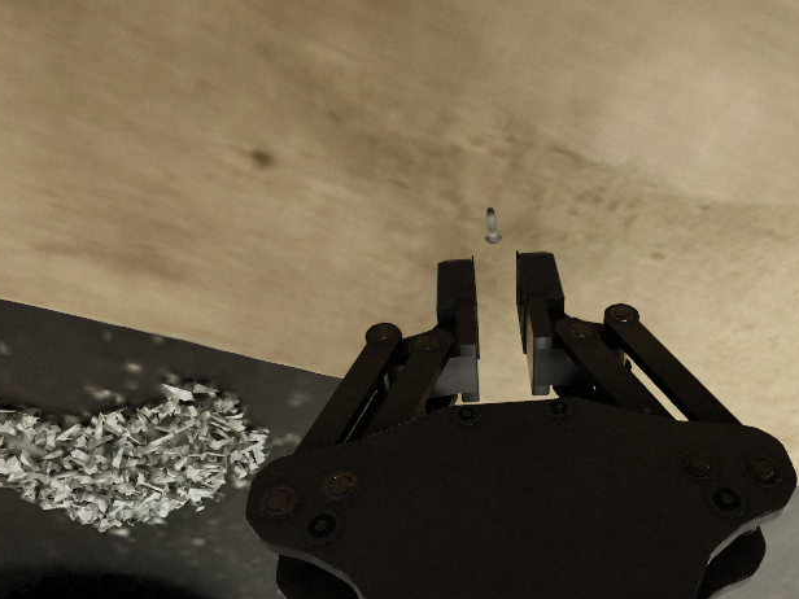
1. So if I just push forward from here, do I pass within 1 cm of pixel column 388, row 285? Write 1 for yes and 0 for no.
0
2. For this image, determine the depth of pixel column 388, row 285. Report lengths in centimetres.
19.4
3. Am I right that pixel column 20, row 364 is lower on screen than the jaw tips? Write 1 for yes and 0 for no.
1
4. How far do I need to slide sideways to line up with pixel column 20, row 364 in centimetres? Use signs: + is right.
-13.9
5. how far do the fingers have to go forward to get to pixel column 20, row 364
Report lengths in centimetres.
1.7
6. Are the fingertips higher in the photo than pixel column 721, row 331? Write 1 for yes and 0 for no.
1
